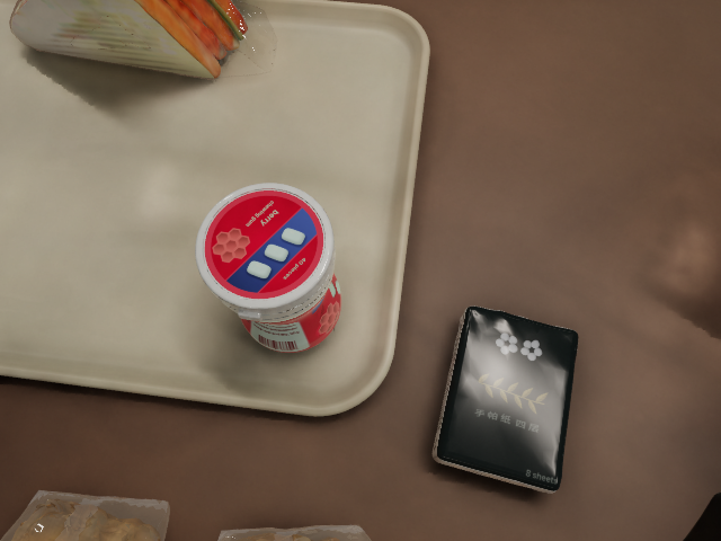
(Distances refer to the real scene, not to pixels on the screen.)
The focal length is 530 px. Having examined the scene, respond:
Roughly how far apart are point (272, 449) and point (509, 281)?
0.501 ft

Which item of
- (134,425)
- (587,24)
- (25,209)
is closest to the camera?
(134,425)

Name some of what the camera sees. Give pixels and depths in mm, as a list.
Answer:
- black pack (523, 384): 245 mm
- red gum bottle (317, 324): 254 mm

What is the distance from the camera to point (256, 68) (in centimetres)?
34.6

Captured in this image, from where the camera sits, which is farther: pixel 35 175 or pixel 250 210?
pixel 35 175

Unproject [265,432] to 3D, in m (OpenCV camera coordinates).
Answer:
(-0.047, 0.080, 0.264)

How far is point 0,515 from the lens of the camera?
0.252 m

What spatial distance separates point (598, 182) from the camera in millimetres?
313

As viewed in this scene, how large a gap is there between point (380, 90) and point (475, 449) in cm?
22.2

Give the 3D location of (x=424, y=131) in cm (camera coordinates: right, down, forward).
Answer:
(3.9, -8.6, 32.9)

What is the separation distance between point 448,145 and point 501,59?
0.078 meters

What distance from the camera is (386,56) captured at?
347 mm

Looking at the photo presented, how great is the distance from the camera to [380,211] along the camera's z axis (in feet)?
1.001

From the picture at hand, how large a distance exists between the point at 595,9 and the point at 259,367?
1.067ft

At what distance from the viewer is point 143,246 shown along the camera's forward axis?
0.300 metres

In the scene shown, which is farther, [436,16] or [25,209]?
[436,16]

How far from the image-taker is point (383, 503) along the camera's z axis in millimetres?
251

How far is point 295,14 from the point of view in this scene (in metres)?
0.357
